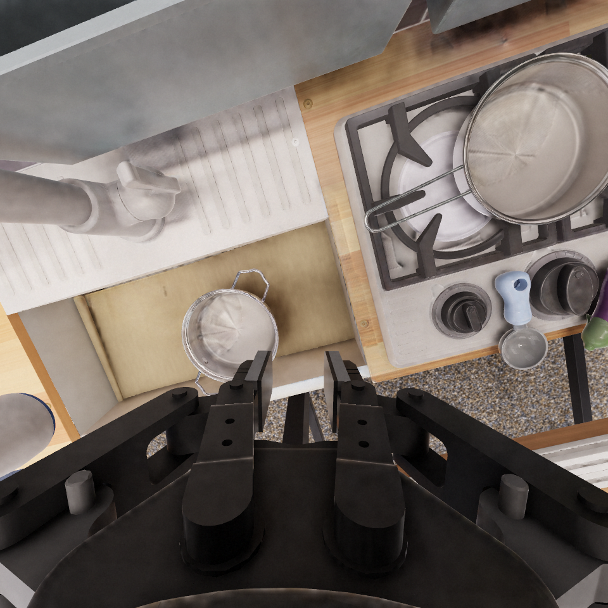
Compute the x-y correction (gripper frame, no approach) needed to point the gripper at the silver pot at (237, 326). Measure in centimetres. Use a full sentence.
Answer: Aligning the claw with the silver pot at (237, 326) in the gripper's own frame takes 6.9 centimetres left and 2.9 centimetres down.
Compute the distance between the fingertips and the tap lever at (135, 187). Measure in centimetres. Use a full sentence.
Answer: Measured from the fingertips, the tap lever at (135, 187) is 14.2 centimetres away.
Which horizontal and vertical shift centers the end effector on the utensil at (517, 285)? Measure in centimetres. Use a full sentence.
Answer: The in-plane displacement between the gripper axis and the utensil at (517, 285) amounts to 17.9 centimetres right and 2.8 centimetres up.
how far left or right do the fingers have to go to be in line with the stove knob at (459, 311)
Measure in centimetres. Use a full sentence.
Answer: To line the gripper up with the stove knob at (459, 311), it needs to move 13.0 centimetres right.
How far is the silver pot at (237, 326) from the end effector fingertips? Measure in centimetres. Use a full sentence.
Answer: Right now, the silver pot at (237, 326) is 20.2 centimetres from the gripper tips.
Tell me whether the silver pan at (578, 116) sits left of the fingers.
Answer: No.
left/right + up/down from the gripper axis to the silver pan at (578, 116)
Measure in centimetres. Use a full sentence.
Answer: The sideways and vertical offset from the gripper's axis to the silver pan at (578, 116) is 18.9 centimetres right and 14.6 centimetres up.
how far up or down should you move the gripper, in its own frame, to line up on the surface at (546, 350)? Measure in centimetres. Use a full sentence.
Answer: The TCP, moving up or down in the gripper's frame to center on the surface at (546, 350), needs to go 2.4 centimetres down.
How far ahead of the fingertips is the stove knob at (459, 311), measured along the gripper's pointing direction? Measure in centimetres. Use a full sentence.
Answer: The axial distance from the jaws to the stove knob at (459, 311) is 10.6 centimetres.
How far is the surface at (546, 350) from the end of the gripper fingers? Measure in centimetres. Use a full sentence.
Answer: The separation between the fingertips and the surface at (546, 350) measures 22.8 centimetres.
